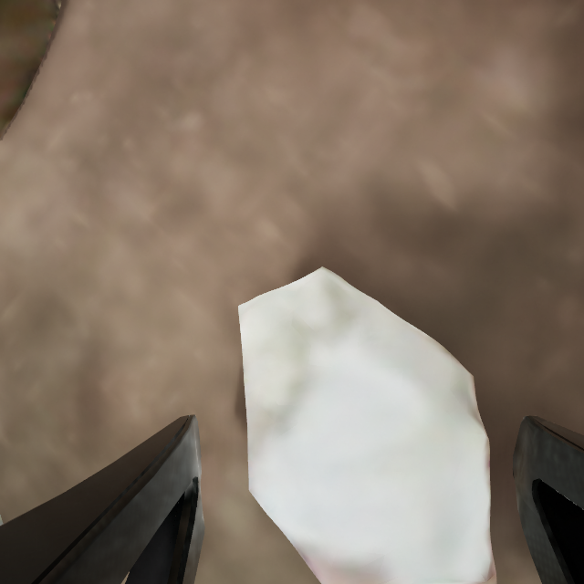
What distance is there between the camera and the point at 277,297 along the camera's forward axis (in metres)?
0.078

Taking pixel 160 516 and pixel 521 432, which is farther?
pixel 521 432

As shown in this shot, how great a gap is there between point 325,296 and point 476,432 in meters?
0.032

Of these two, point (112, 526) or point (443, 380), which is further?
point (443, 380)

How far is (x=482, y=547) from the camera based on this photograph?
7.0cm

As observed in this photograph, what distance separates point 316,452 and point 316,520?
0.43 inches

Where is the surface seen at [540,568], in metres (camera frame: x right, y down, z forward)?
(0.044, 0.049, 0.077)

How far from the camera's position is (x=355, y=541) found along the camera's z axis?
0.070m

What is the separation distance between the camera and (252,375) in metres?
0.081

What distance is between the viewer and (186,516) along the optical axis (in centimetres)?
8.2

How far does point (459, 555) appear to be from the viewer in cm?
6.8

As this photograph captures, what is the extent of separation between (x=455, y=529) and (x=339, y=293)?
41 millimetres

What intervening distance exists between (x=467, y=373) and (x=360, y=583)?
39mm

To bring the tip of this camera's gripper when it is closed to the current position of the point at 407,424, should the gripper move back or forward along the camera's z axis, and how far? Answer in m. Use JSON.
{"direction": "back", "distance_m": 0.019}

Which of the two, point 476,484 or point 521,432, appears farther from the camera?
point 521,432

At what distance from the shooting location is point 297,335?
0.076m

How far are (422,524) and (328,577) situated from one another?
0.020m

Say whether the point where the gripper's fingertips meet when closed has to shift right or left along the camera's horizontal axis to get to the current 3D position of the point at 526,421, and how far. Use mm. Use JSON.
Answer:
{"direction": "right", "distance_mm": 33}

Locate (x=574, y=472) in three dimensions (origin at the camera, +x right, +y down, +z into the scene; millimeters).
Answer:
(45, 29, 70)

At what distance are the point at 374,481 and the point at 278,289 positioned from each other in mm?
36

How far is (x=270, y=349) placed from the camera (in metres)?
0.080

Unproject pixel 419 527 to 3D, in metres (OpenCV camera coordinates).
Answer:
(0.020, 0.037, 0.068)

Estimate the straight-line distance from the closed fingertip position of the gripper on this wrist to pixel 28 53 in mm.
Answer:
128

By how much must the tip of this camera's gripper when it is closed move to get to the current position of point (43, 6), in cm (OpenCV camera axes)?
(-7.8, -10.6, 2.5)

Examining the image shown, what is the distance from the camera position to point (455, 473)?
0.221 ft
